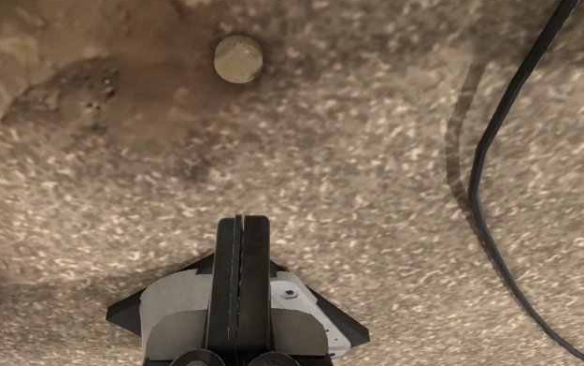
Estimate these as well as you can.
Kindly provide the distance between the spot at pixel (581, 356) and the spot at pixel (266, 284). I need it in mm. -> About 616 millimeters, straight-line.
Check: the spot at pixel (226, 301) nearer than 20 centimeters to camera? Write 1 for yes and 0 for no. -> 1
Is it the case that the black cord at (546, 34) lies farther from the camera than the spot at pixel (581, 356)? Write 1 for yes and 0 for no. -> 0
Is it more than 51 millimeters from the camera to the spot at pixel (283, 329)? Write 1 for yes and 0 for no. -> 1
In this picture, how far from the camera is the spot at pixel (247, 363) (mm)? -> Roughly 106 millimeters.
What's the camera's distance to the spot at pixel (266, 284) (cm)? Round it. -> Roughly 12 centimeters.
